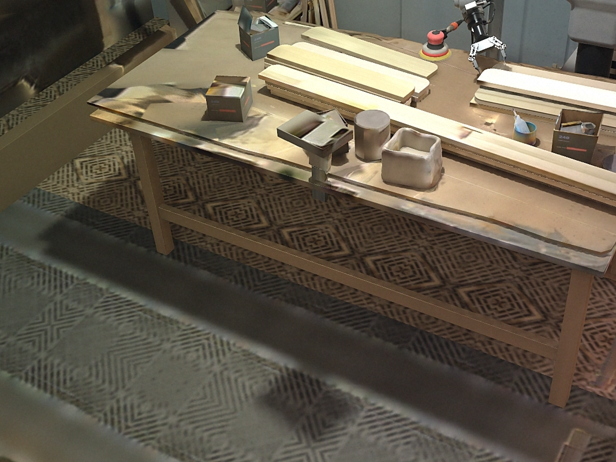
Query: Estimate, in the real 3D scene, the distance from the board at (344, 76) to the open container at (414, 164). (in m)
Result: 0.6 meters
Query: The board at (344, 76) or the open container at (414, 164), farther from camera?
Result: the board
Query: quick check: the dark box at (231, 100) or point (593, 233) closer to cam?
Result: point (593, 233)
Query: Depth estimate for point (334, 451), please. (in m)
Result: 2.8 meters
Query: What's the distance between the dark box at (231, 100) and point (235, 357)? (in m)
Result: 0.9 meters
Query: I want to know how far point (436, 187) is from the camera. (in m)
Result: 2.6 meters
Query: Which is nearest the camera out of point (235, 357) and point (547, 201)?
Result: point (547, 201)
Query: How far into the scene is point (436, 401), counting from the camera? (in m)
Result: 2.9 meters
